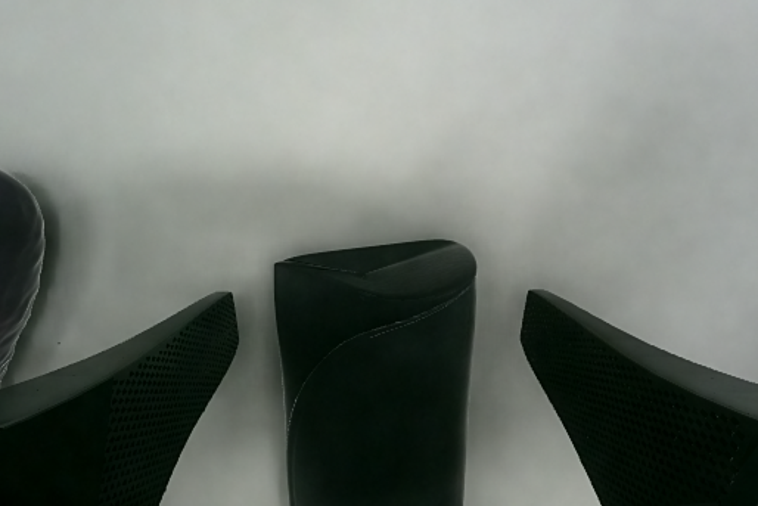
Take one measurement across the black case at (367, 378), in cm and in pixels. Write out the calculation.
Physical span ≈ 6.7 cm
Edges: (281, 379), (471, 378)
Span in the image = √((471 - 281)² + (379 - 378)²) = 190 px
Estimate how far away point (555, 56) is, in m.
0.119
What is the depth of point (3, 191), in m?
0.102
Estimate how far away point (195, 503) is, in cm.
15.4
